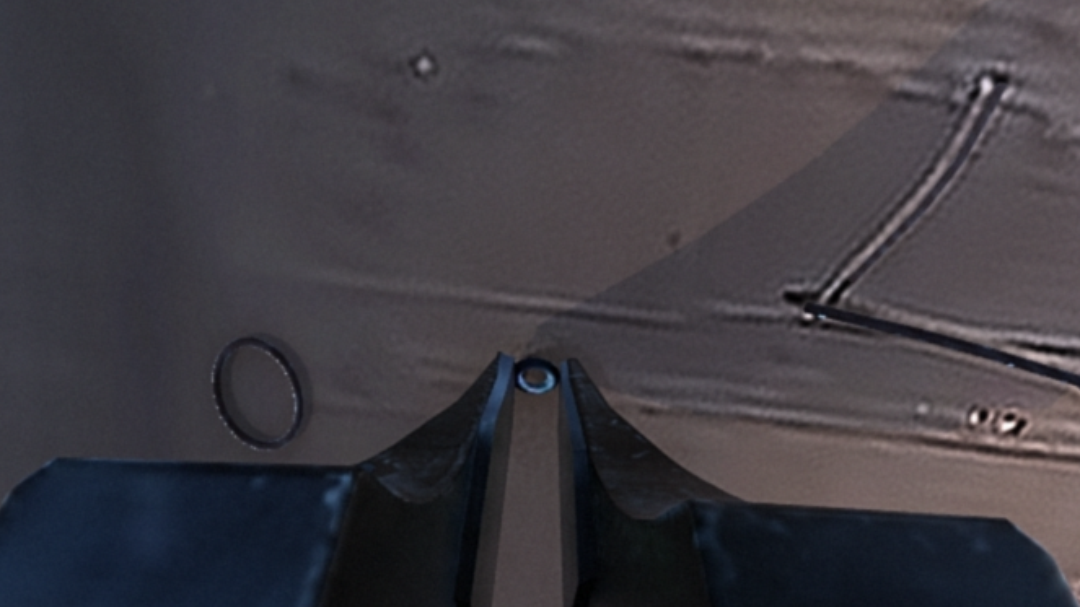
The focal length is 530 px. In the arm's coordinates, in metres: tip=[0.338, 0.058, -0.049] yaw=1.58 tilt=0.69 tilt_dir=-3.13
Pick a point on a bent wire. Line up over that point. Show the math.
Bent wire: at (929, 200)
Going straight down, the gripper lands at: (536, 340)
Gap right in the picture ≈ 0.101 m
Gap up in the picture ≈ 0.044 m
Picture right, in the arm's axes = (cos(yaw), sin(yaw)) = (cos(1.58), sin(1.58)) = (-0.009, 1.000)
Picture up, in the arm's axes = (-sin(yaw), cos(yaw)) = (-1.000, -0.009)
Move = gap right * picture right + gap up * picture up = 0.101 * (-0.009, 1.000) + 0.044 * (-1.000, -0.009) = (-0.045, 0.101) m
Target = tip + move = (0.338, 0.058) + (-0.045, 0.101) = (0.293, 0.159) m
Length of the move = sqrt((-0.045)^2 + 0.101^2) = 0.111 m
Lined up before moving (within 0.02 m)? 0.111 >= 0.02, so no
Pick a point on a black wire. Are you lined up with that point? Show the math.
Black wire: at (947, 340)
Going straight down, the gripper lands at: (536, 340)
Gap right in the picture ≈ 0.113 m
Gap up in the picture ≈ 0.007 m
Picture right, in the arm's axes = (cos(yaw), sin(yaw)) = (cos(1.58), sin(1.58)) = (-0.009, 1.000)
Picture up, in the arm's axes = (-sin(yaw), cos(yaw)) = (-1.000, -0.009)
Move = gap right * picture right + gap up * picture up = 0.113 * (-0.009, 1.000) + 0.007 * (-1.000, -0.009) = (-0.008, 0.113) m
Target = tip + move = (0.338, 0.058) + (-0.008, 0.113) = (0.330, 0.171) m
Length of the move = sqrt((-0.008)^2 + 0.113^2) = 0.113 m
Lined up (within 0.02 m)? 0.113 >= 0.02, so no
